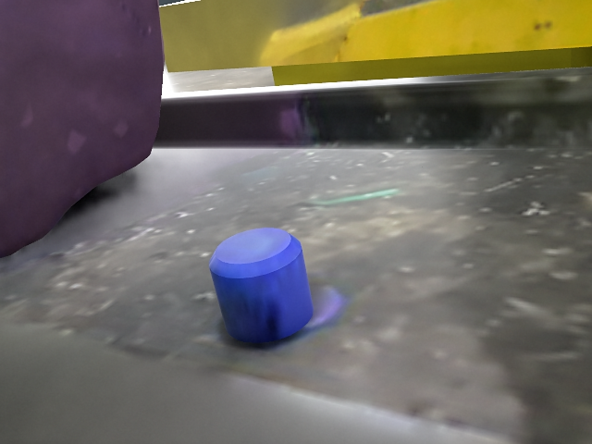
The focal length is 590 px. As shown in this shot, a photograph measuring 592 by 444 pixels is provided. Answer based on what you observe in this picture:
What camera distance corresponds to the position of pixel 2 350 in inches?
7.43

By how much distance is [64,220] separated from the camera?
29.1 centimetres

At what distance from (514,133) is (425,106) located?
0.045 meters

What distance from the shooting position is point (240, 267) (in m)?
0.159

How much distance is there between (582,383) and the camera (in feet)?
0.431

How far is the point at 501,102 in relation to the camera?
0.906 feet

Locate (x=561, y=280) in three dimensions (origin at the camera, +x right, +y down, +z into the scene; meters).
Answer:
(0.075, 0.017, 0.169)

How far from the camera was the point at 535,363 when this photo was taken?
0.140 metres

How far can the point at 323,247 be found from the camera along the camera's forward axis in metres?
0.215

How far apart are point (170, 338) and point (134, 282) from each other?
0.045 metres

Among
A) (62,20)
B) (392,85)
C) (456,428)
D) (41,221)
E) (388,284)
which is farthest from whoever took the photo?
(392,85)

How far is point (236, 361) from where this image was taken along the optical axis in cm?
16.1

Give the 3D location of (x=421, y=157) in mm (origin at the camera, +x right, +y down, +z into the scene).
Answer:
(60, -31, 283)

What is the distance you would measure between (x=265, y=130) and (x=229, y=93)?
39mm

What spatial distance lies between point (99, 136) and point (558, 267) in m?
0.209

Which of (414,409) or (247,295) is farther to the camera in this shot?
(247,295)

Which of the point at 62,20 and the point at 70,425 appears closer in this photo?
the point at 70,425

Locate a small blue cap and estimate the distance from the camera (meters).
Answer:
(269, 269), 0.158 meters
